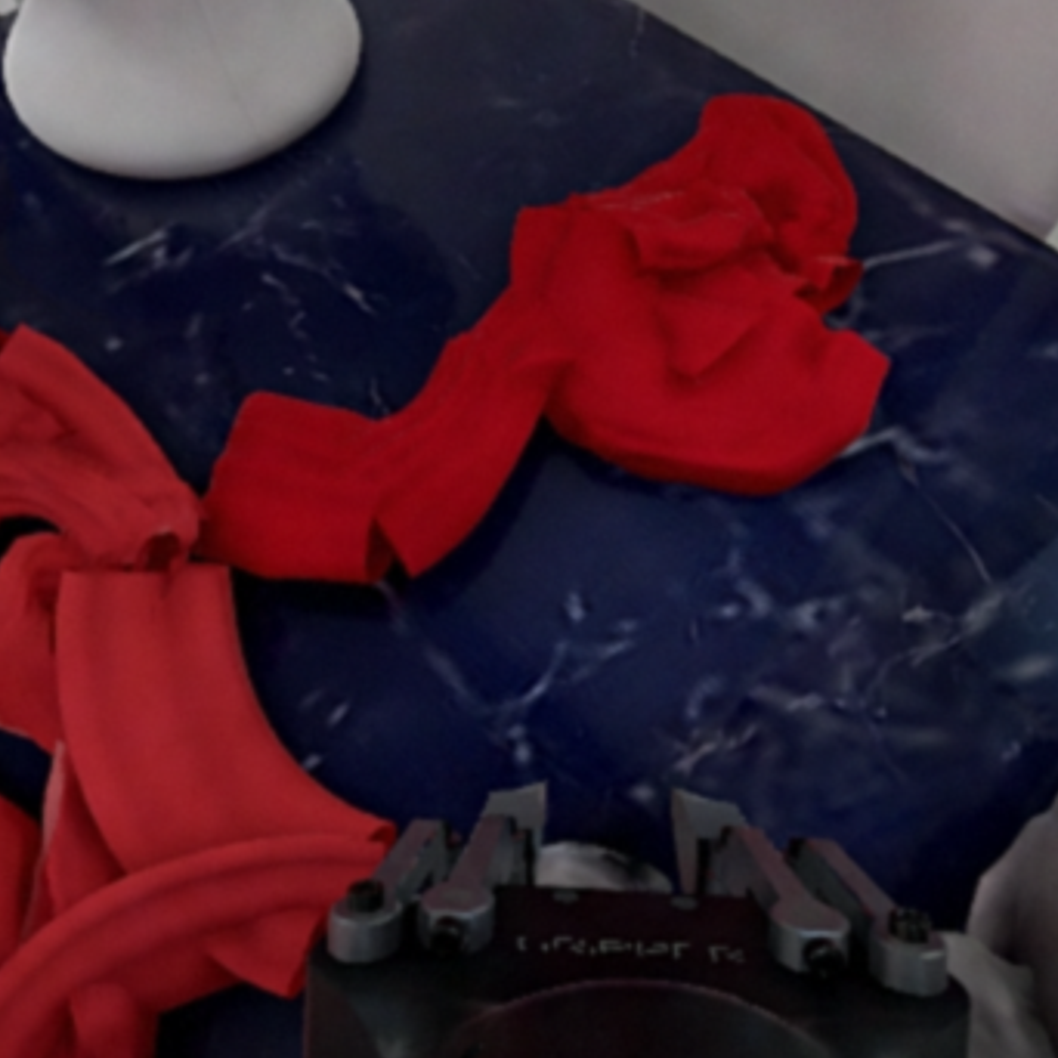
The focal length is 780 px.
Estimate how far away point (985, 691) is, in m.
0.242
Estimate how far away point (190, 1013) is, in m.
0.210
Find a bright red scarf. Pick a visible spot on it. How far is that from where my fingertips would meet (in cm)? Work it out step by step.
Where the fingertips would meet: pixel (608, 796), depth ~ 22.6 cm
Bright red scarf: pixel (666, 270), depth ~ 27.5 cm
Ahead = object depth - fingertip depth = 27.5 - 22.6 = 4.9 cm
Right of the fingertips ~ 2.5 cm
Down from the fingertips ~ -17.0 cm
Straight-line distance = sqrt(ahead**2 + right**2 + down**2) = sqrt(4.9**2 + 2.5**2 + (-17.0)**2) = 17.9 cm
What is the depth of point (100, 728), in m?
0.209
